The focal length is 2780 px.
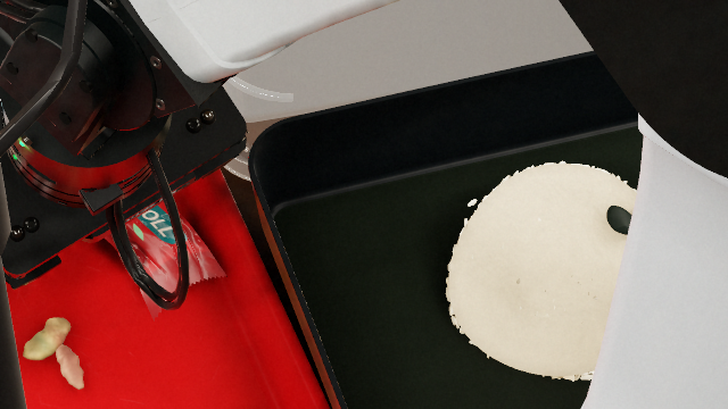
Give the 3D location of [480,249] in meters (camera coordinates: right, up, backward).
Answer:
(0.046, -0.018, -1.102)

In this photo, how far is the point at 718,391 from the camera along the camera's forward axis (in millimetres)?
768

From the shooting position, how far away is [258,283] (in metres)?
1.086

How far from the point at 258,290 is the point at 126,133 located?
0.205 meters

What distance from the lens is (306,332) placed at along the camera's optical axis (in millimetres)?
1068

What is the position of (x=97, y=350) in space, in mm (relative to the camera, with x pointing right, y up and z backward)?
(-104, -57, -1081)

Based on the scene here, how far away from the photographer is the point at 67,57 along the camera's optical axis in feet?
2.587

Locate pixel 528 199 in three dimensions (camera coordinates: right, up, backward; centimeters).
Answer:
(6.6, 0.2, -110.7)

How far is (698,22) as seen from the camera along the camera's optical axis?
63.9 centimetres

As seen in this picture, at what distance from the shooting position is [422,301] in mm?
1103

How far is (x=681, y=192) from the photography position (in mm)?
716

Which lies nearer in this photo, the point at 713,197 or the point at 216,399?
the point at 713,197

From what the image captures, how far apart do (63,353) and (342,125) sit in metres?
0.146

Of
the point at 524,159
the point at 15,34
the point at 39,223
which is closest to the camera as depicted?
the point at 15,34

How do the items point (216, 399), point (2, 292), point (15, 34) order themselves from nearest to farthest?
point (2, 292)
point (15, 34)
point (216, 399)

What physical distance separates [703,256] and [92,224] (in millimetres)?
319

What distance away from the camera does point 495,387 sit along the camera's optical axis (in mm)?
1078

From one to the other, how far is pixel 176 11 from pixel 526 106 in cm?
36.7

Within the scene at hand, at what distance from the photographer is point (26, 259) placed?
0.986 m

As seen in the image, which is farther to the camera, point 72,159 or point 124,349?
point 124,349

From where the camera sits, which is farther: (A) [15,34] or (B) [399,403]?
(B) [399,403]

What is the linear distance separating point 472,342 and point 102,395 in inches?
5.76

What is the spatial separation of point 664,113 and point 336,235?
1.520ft
